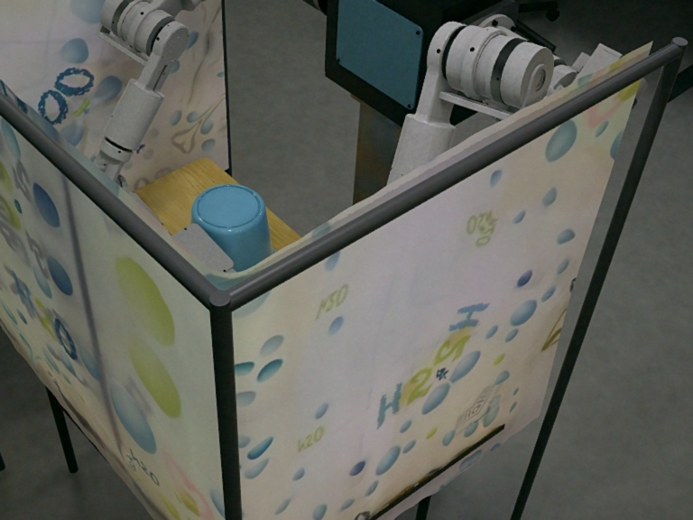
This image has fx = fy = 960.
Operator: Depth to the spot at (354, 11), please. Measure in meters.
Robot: Approx. 1.78 m.
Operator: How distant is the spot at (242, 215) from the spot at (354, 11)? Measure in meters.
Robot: Approx. 0.47 m.
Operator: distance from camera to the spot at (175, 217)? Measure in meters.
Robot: Approx. 2.20 m.
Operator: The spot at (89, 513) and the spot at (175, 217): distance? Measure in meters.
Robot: Approx. 0.85 m.
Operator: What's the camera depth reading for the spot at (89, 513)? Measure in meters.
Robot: Approx. 2.49 m.
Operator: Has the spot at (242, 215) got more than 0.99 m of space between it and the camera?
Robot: Yes.
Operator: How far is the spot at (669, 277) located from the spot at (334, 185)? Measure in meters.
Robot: Approx. 1.19 m.
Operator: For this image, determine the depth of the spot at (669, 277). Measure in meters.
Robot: Approx. 3.20 m.
